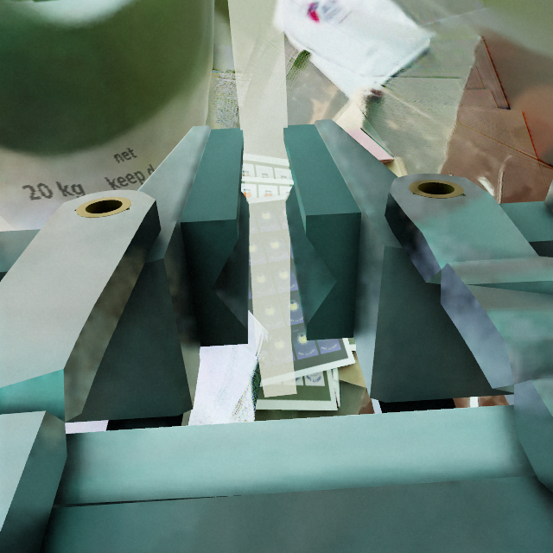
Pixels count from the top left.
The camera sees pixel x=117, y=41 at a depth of thirty-nine centimetres.
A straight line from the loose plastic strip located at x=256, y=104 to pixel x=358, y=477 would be nine centimetres long.
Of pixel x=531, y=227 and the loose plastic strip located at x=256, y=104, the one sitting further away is the loose plastic strip located at x=256, y=104.
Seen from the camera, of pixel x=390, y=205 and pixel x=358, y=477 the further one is pixel x=390, y=205.
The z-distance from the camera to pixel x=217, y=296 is seven centimetres.
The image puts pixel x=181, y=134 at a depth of fifty-eight centimetres.
